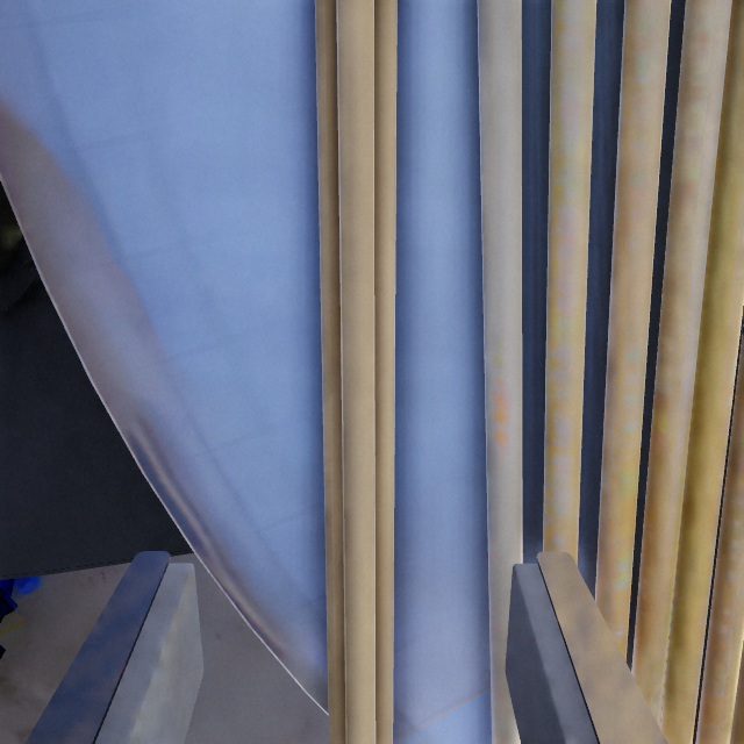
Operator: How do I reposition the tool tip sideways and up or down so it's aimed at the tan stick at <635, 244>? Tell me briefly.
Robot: Approximately 64 mm to the right and 28 mm up.
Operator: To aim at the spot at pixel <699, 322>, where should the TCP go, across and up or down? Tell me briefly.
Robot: Correction is 83 mm to the right and 8 mm up.
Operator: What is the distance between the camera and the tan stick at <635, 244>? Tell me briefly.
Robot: Depth: 186 mm.
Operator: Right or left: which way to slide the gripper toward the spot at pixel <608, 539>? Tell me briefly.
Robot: right
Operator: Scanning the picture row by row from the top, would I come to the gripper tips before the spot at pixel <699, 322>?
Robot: No.
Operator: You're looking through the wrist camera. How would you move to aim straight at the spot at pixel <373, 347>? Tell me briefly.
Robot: Shift 3 mm to the right and 3 mm up.
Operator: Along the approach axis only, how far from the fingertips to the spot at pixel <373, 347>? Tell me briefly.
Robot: Still 99 mm.
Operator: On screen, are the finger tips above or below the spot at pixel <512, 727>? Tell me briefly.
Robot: The finger tips appear above the spot at pixel <512, 727> in the image.
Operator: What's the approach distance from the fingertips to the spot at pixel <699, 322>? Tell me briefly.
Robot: About 102 mm along the axis.
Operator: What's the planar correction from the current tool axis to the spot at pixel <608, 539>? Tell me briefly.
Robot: Move 67 mm to the right and 53 mm down.
